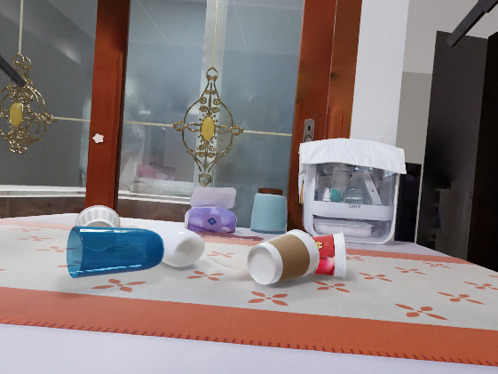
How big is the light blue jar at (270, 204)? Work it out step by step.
True span ≈ 14.0 cm
Endpoints: (268, 233), (272, 188)
Apparent span = √((272 − 268)² + (233 − 188)²) = 45 px
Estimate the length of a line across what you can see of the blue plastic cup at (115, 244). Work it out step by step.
True span ≈ 5.9 cm
Endpoints: (115, 227), (115, 273)
Apparent span = 273 − 227 = 46 px
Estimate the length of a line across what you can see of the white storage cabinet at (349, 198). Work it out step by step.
True span ≈ 30.4 cm
Endpoints: (346, 241), (354, 139)
Apparent span = √((354 − 346)² + (241 − 139)²) = 102 px
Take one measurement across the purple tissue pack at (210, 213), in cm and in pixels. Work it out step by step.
True span ≈ 12.8 cm
Endpoints: (210, 232), (211, 187)
Apparent span = √((211 − 210)² + (232 − 187)²) = 45 px
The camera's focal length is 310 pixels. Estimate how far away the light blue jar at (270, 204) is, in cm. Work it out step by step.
Depth = focal length × true span ÷ apparent span = 310 × 14.0 ÷ 45 = 96.4 cm
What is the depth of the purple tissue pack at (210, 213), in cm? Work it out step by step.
Depth = focal length × true span ÷ apparent span = 310 × 12.8 ÷ 45 = 88.2 cm
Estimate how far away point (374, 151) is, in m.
0.908
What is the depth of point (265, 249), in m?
0.417
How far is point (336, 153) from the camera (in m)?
0.886
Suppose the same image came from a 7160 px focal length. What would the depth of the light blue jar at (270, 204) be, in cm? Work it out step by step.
Depth = focal length × true span ÷ apparent span = 7160 × 14.0 ÷ 45 = 2227.6 cm
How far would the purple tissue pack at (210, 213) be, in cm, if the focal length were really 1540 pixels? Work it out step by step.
Depth = focal length × true span ÷ apparent span = 1540 × 12.8 ÷ 45 = 438.0 cm
